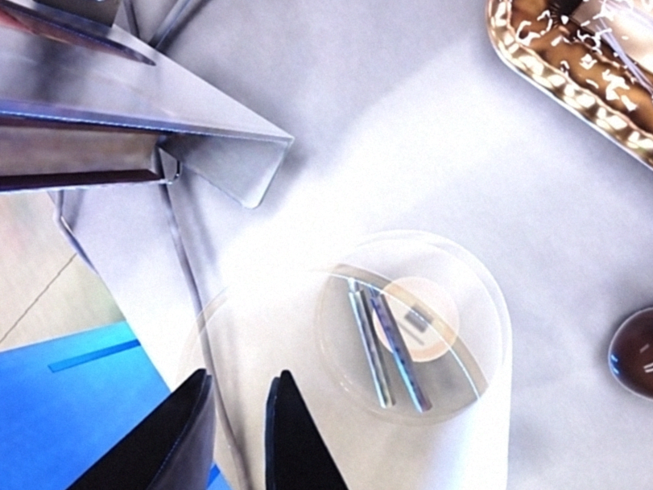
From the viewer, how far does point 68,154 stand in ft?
0.517

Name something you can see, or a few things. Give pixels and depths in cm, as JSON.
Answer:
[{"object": "cable", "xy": [183, 2], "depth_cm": 19.8}, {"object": "reading stand", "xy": [62, 21], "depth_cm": 15.1}, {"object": "steel spacer", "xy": [368, 335], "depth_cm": 18.3}]

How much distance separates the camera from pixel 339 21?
7.31 inches

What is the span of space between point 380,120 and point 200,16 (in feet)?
0.303

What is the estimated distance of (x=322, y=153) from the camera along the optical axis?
195 mm

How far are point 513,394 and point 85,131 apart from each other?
172 millimetres

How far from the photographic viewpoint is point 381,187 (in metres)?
0.189

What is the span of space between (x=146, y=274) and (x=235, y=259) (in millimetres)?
52

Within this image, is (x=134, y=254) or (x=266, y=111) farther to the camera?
(x=134, y=254)

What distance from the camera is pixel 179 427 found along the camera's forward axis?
69 mm

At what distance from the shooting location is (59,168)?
0.511ft

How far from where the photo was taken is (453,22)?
0.560 feet

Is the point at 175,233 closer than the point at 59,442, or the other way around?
the point at 175,233

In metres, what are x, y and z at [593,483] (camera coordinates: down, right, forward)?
(0.082, 0.092, 0.175)

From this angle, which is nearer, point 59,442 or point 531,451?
point 531,451

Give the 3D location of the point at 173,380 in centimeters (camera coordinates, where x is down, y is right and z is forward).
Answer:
(6.6, -7.5, 24.1)

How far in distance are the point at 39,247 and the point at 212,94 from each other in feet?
4.587

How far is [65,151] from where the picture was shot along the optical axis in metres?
0.156
